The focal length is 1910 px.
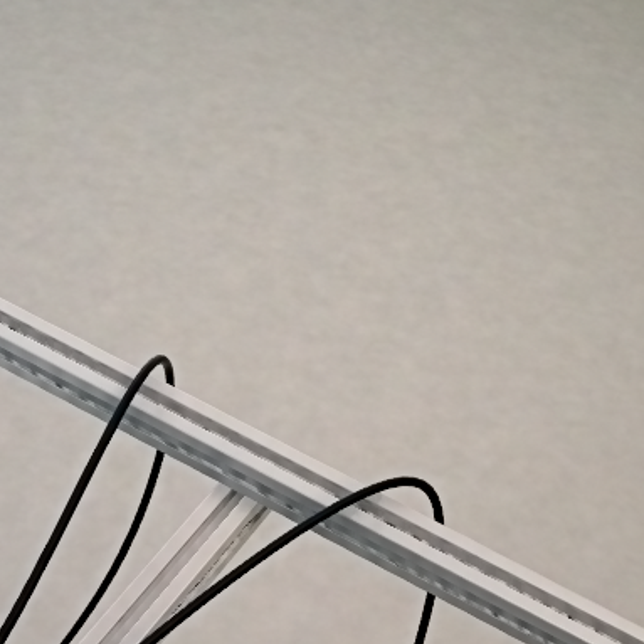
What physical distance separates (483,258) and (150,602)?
127.5 cm

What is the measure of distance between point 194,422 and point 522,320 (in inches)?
45.77

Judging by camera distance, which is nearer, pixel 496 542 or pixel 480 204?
pixel 496 542

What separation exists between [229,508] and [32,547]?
0.902 metres

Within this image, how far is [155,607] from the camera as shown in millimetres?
760

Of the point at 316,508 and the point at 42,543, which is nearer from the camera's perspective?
the point at 316,508

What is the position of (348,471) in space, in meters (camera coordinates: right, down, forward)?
(0.025, 0.139, 1.778)

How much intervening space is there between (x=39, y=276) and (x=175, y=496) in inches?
12.46

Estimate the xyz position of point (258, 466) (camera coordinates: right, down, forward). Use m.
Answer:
(-0.026, 0.060, 0.793)

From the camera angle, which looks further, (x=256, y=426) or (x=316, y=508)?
(x=256, y=426)

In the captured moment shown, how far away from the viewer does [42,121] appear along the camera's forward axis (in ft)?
6.881

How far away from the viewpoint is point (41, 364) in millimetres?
827

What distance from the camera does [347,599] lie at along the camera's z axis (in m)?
1.672

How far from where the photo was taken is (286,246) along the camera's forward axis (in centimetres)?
199.2

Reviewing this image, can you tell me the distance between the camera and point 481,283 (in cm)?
198.1

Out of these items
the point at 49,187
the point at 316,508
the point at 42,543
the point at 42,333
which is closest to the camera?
the point at 316,508

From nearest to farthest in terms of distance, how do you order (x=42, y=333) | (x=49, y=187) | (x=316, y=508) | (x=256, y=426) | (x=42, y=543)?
(x=316, y=508) → (x=42, y=333) → (x=42, y=543) → (x=256, y=426) → (x=49, y=187)

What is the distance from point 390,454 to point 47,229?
17.62 inches

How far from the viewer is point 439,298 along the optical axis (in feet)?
6.426

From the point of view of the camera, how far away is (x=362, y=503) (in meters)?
0.790

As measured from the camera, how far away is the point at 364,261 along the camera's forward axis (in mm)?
1987

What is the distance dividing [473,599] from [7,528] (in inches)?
38.57

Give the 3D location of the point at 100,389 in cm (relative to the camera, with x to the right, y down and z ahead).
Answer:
(-9.5, 2.9, 81.6)
